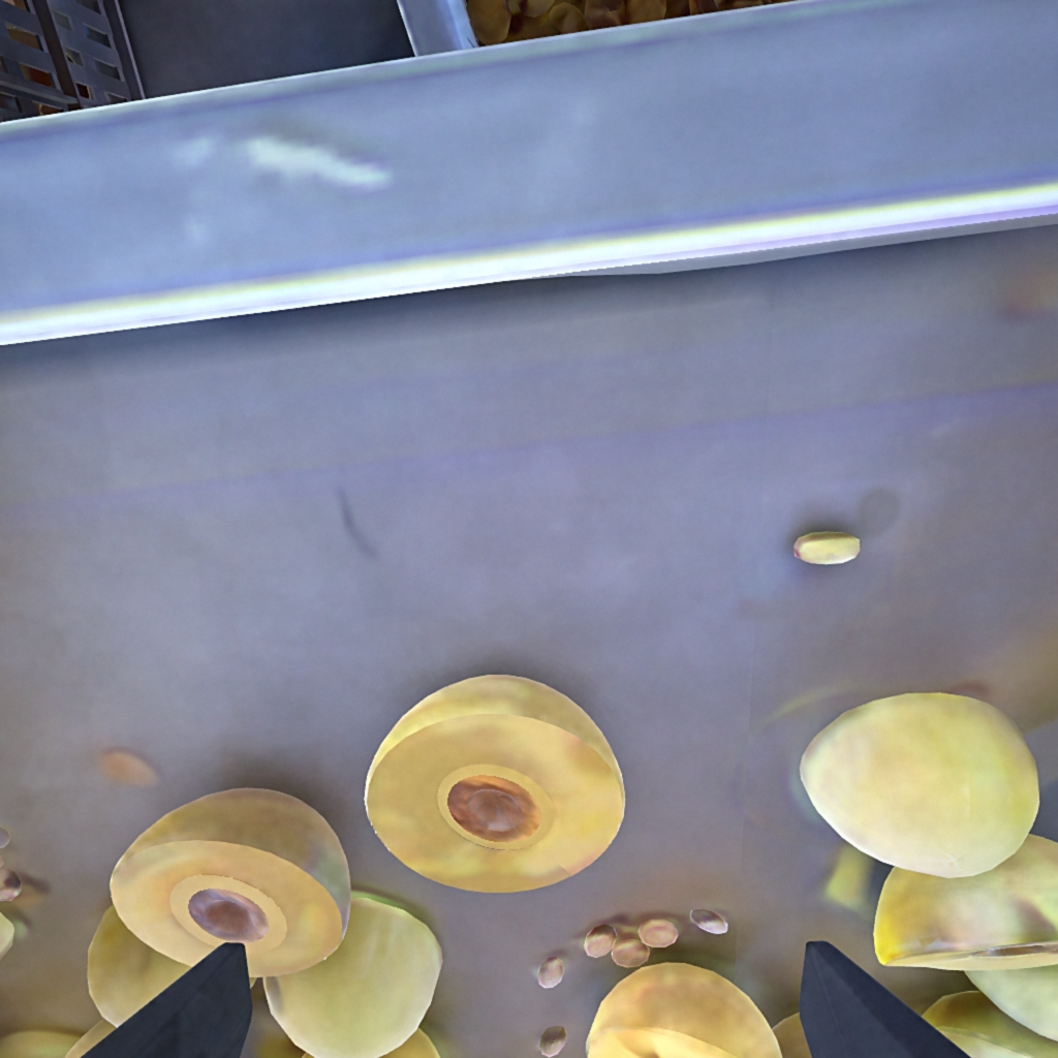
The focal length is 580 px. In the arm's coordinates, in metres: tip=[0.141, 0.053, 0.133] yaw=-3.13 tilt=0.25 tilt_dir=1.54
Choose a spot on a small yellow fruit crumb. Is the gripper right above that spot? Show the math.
Small yellow fruit crumb: pixel (837, 551)
Where the gripper would land: (529, 734)
Error right in the image ≈ 0.073 m
Error up in the image ≈ 0.032 m
Image right, in the arm's axes = (cos(yaw), sin(yaw)) = (cos(-3.13), sin(-3.13)) = (-1.000, -0.012)
Image up, in the arm's axes = (-sin(yaw), cos(yaw)) = (0.012, -1.000)
Move = error right × image right + error up × image up = 0.073 × (-1.000, -0.012) + 0.032 × (0.012, -1.000) = (-0.073, -0.033) m
Goal = tip + move = (0.141, 0.053) + (-0.073, -0.033) = (0.068, 0.020) m
Length of the move = √((-0.073)² + (-0.033)²) = 0.080 m
Lined up (within 0.02 m)? 0.080 ≥ 0.02, so no
